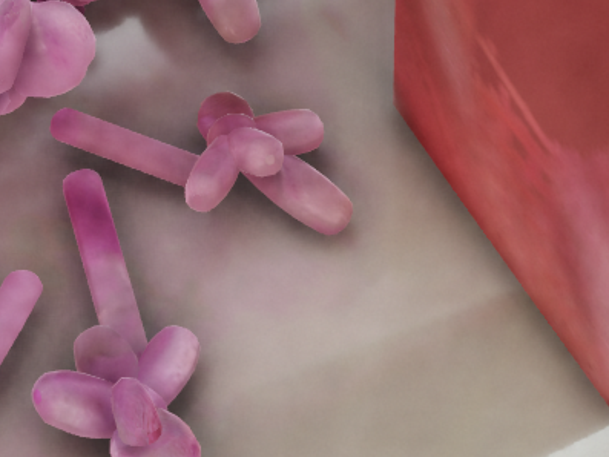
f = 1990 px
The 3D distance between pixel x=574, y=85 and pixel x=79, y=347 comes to 10.4 centimetres.
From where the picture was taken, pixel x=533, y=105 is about 32.1 centimetres away.
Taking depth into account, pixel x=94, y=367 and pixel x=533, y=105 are 9.1 centimetres apart.
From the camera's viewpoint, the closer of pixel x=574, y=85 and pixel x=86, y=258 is pixel x=574, y=85.
